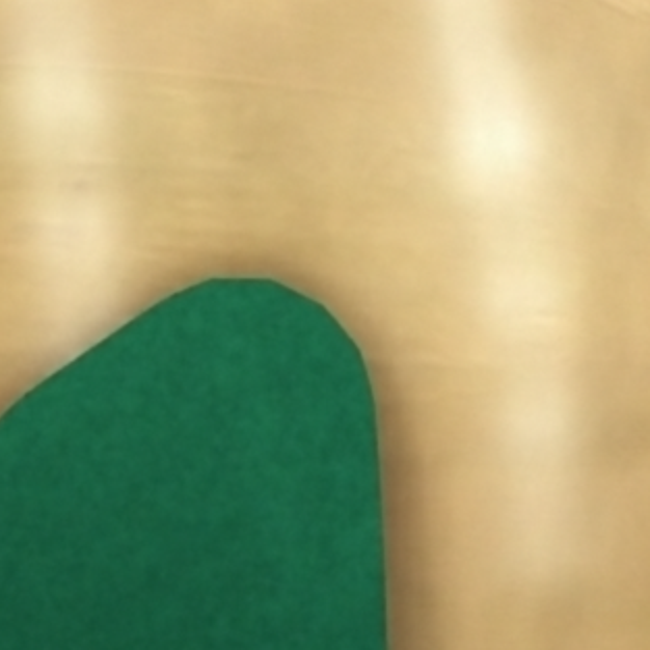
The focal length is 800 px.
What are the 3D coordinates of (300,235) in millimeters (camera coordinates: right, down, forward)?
(-4, -15, 135)

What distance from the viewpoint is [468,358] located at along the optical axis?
0.140m

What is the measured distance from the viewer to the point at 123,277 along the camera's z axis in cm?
12.8

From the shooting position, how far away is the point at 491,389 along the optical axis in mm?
140

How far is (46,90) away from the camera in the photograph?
127mm

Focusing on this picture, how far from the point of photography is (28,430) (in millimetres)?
109

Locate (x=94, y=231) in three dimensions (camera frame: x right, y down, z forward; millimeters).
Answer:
(-38, -16, 127)

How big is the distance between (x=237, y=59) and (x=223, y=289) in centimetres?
4.3

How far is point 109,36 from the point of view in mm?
130

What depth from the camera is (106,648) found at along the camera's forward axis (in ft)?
0.338

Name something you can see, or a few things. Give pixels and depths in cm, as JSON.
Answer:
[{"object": "green cloth", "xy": [241, 482], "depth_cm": 11.4}]

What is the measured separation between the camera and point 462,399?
139mm
